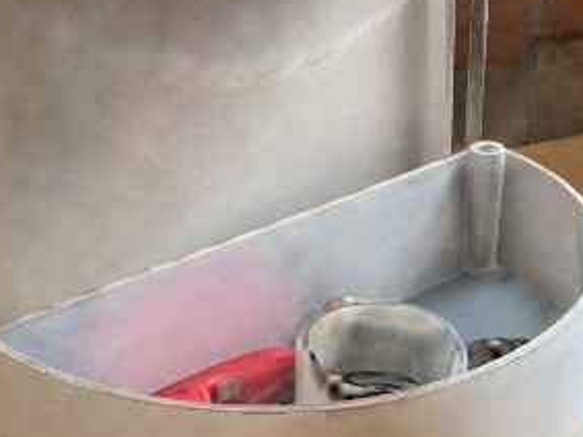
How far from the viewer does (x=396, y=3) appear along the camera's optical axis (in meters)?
0.194

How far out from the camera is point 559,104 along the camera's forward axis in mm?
371

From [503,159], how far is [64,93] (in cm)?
8.6

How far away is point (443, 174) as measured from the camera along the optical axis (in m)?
0.203

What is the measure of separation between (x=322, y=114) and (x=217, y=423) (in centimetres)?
6.7

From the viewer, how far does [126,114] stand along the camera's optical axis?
0.157 m

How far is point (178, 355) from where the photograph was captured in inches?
6.83

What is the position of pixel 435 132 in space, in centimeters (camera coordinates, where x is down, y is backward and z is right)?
(-1.5, -21.3, 2.5)

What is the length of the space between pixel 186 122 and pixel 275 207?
0.026 m

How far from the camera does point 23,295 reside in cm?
15.3

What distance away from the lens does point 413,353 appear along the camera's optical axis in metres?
0.179

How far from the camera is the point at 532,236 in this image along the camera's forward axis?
204mm

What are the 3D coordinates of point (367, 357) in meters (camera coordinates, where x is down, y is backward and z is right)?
(0.021, -0.181, 0.011)

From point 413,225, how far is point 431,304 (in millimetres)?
14

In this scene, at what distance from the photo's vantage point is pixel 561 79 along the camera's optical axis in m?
0.368

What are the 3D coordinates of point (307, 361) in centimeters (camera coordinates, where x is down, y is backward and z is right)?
(2.0, -16.5, 0.2)

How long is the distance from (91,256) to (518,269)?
8.3 cm
